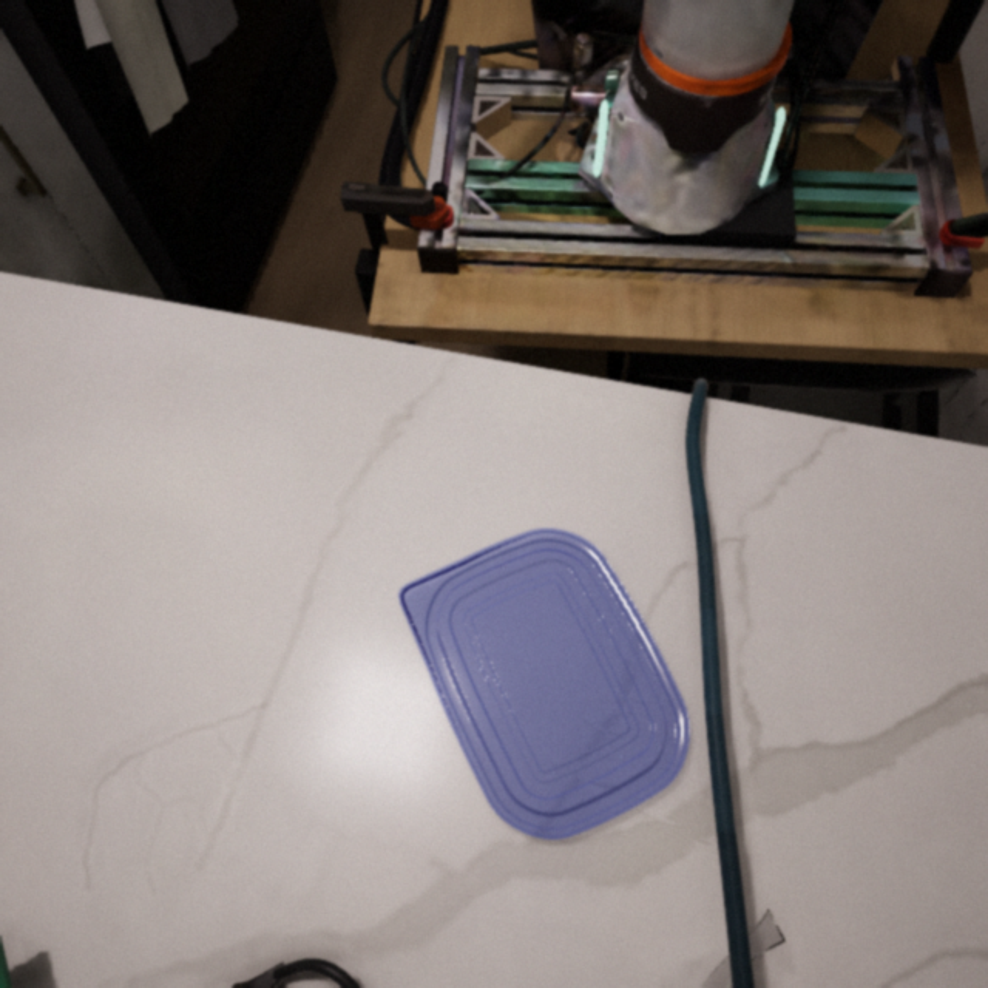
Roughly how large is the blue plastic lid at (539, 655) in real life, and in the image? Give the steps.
Real size ≈ 16.4 cm
Edge pixels: (488, 546), (615, 816)
Size in pixels = √((615 − 488)² + (816 − 546)²) = 298 px
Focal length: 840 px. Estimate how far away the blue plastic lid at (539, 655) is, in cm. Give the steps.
Distance = focal length × real size / size in pixels = 840 × 16.4 / 298 = 46.2 cm
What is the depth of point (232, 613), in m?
0.49
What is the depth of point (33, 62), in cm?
112.2
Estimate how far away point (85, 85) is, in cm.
114.0
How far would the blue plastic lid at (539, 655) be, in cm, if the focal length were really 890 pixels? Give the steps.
Distance = focal length × real size / size in pixels = 890 × 16.4 / 298 = 49.0 cm
